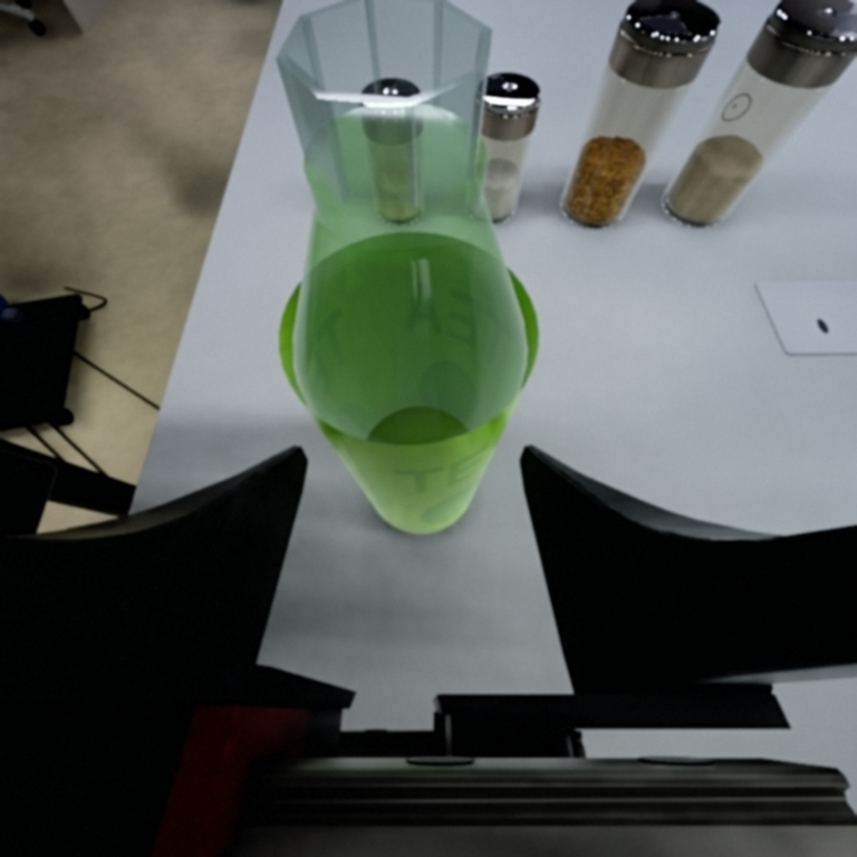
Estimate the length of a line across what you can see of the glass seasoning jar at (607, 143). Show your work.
Physical size: about 5.4 cm
Endpoints: (582, 135), (652, 159)
Size in pixels = sqrt((652 - 582)^2 + (159 - 135)^2) = 74 px
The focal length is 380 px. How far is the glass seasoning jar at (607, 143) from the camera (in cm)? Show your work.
Depth = focal length * physical size / size in pixels = 380 * 5.4 / 74 = 27.7 cm
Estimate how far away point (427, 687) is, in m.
0.20
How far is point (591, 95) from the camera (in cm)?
40.3
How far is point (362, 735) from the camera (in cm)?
9.0
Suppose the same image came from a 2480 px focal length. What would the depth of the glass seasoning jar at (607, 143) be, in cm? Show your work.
Depth = focal length * physical size / size in pixels = 2480 * 5.4 / 74 = 181.0 cm
